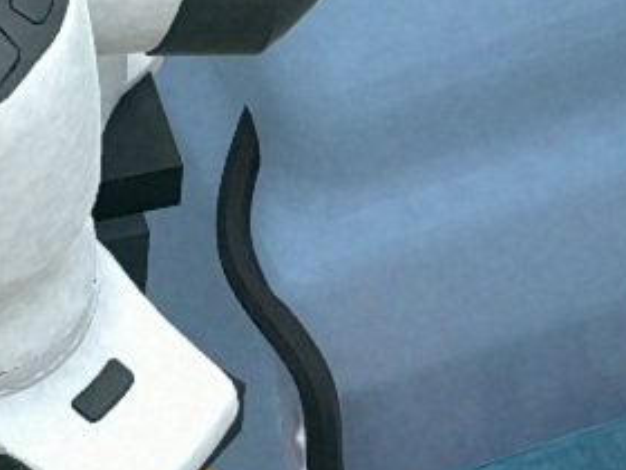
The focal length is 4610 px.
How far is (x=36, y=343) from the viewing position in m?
1.304

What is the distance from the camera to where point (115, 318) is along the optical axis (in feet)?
4.374

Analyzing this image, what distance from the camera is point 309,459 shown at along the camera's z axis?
1863 millimetres

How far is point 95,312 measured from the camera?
133.2 cm

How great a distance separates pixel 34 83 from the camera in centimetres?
122.0

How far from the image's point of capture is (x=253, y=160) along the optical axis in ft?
6.101

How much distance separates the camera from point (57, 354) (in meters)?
1.317

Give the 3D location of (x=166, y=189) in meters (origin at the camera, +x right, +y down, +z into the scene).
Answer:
(-0.057, -0.018, 1.792)

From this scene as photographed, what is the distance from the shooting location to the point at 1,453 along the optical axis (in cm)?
131.1

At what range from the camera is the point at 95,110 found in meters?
1.259
